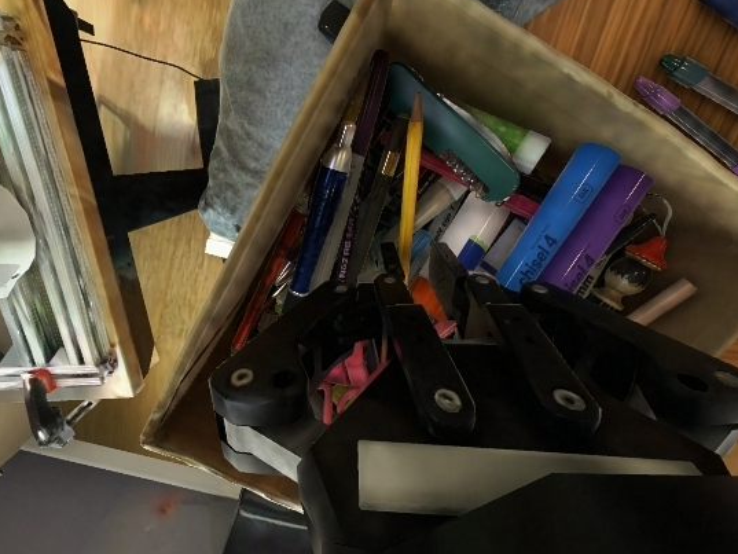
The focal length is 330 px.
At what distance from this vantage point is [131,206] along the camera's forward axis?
1.767ft

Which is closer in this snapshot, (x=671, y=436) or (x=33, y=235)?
(x=671, y=436)

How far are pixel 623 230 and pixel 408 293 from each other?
12.8 centimetres

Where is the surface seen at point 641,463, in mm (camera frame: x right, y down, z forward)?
(49, 33, 68)

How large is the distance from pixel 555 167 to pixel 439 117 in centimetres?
8.8

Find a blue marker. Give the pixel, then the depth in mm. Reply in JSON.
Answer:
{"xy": [598, 165], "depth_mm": 150}

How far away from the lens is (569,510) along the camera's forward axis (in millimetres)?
37

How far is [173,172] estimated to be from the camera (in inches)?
26.47

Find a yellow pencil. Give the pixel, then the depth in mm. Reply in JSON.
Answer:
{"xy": [412, 175], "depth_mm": 153}

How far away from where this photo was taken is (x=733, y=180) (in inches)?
4.90

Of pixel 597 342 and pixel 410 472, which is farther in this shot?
pixel 597 342

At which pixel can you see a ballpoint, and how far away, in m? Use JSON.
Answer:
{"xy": [316, 235], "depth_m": 0.157}

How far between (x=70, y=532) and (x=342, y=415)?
188.6cm

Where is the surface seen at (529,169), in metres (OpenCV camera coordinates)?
(0.079, -0.056, 0.164)

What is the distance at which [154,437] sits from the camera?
0.529ft

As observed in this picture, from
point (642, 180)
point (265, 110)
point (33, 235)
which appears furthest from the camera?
point (265, 110)

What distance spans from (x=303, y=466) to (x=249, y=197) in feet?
2.335

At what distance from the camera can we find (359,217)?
181 mm

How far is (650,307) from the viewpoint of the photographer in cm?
17.6

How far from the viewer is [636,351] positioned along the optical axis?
0.098 meters
